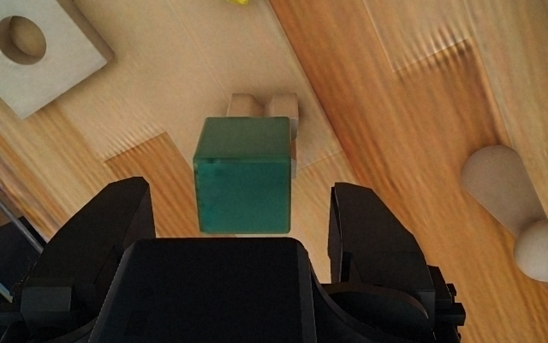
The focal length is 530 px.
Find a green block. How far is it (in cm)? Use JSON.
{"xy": [244, 188], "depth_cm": 16.0}
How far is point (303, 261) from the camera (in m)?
0.080
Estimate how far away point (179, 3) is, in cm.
18.8
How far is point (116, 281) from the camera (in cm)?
7.6
